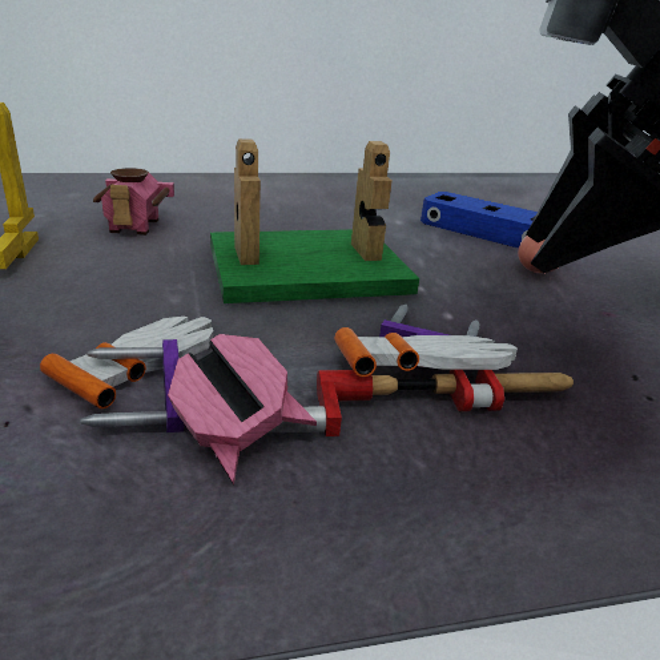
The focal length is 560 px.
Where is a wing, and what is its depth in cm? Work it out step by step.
Pixel: (415, 346)
Endpoints: (340, 351), (510, 362)
Span in the image = sqrt((510 - 340)**2 + (362 - 351)**2) = 170 px
Real span ~ 10.6 cm
Depth = focal length * real span / span in the image = 560 * 10.6 / 170 = 34.9 cm
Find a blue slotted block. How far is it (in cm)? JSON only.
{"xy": [467, 218], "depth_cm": 62.8}
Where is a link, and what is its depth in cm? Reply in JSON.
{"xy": [170, 361], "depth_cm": 33.5}
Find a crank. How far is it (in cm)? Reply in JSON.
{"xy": [489, 398], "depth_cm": 33.2}
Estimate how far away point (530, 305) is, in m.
0.48
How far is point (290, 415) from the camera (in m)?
0.29
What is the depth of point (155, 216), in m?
0.61
